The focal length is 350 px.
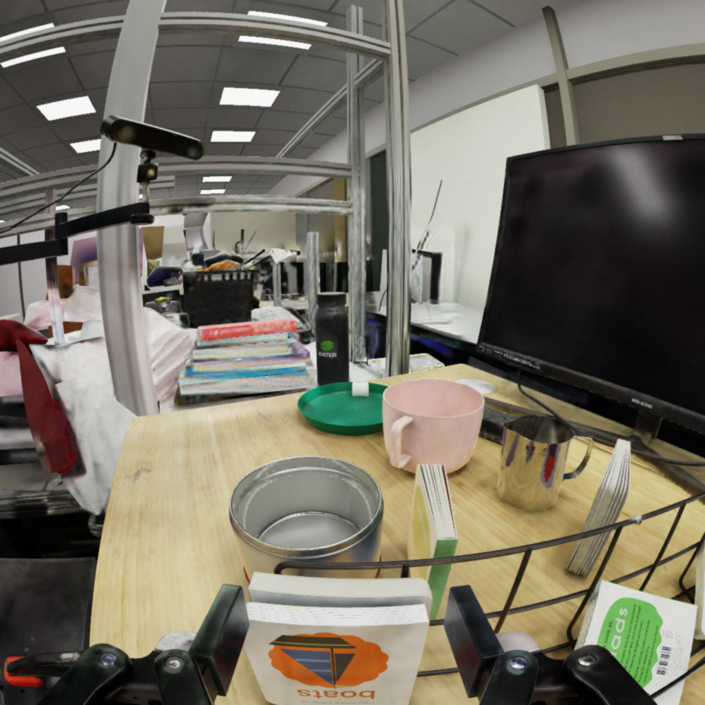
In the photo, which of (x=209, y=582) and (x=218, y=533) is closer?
(x=209, y=582)

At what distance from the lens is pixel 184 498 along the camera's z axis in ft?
1.13

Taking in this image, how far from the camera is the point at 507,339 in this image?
0.63 m

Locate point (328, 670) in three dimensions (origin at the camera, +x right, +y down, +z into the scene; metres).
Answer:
(-0.012, 0.161, 0.125)

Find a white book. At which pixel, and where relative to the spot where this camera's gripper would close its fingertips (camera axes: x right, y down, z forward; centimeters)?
(613, 482), offset (20.0, 0.7, 9.2)

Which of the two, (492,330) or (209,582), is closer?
(209,582)

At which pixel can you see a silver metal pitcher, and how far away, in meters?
(527, 471), 0.313 meters

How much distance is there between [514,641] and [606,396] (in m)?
0.50

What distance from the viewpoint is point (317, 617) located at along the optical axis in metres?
0.12

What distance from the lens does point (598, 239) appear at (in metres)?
0.45

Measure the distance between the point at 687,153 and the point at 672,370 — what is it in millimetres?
331

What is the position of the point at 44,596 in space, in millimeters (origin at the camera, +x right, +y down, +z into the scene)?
(-331, 262, 203)

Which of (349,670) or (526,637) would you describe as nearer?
(526,637)

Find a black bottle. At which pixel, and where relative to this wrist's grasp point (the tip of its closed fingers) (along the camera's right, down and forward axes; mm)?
(328, 303), offset (-53, -201, 680)

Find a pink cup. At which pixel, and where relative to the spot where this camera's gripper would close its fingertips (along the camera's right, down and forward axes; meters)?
[439,406], offset (0.126, -0.015, 0.374)

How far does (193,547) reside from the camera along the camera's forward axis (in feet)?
0.90

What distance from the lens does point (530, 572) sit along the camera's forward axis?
0.780 ft

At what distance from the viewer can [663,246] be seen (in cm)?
35.1

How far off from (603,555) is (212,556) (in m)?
0.37

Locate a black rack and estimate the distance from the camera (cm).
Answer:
(586, 592), 16.0 cm

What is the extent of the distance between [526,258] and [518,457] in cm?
42.6

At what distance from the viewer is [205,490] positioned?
36.5cm
